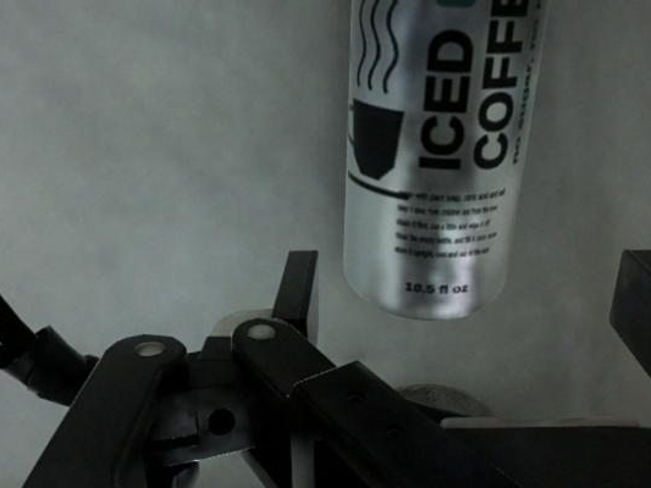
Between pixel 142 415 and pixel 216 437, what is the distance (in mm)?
22

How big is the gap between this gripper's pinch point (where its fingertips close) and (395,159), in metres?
0.04

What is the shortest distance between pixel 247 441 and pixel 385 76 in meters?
0.11

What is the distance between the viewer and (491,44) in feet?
0.53

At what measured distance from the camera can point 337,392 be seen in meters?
0.09

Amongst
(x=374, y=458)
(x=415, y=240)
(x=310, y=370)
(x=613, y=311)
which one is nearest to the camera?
(x=374, y=458)

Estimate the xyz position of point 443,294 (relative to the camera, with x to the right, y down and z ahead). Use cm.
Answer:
(3.7, 1.6, 19.4)

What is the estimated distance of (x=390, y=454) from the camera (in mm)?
76

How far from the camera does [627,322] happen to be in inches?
5.87

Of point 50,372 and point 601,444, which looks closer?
point 601,444

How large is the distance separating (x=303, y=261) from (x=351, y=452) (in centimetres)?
7.2

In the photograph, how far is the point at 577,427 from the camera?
9.0 centimetres

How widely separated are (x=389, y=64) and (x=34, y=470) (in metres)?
0.13

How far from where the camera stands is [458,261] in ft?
0.62

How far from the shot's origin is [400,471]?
0.240 feet

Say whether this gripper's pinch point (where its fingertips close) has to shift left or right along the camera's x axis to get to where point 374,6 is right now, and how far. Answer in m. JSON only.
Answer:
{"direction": "left", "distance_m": 0.021}

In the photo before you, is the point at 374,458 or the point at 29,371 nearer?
the point at 374,458

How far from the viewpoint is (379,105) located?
0.584 ft

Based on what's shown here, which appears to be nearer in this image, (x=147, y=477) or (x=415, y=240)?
(x=147, y=477)

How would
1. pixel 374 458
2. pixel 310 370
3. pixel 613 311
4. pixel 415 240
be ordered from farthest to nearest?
pixel 415 240, pixel 613 311, pixel 310 370, pixel 374 458

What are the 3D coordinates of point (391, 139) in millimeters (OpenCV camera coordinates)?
(19, -30, 179)

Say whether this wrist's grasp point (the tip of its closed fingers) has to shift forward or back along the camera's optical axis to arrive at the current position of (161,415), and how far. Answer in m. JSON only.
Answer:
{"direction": "back", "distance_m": 0.060}

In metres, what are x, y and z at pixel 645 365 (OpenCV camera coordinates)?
(0.073, 0.028, 0.140)

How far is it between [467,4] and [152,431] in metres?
0.12

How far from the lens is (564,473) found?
0.08m

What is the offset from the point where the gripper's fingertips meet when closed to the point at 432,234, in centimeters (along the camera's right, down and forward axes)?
(-0.2, -1.0, 2.0)
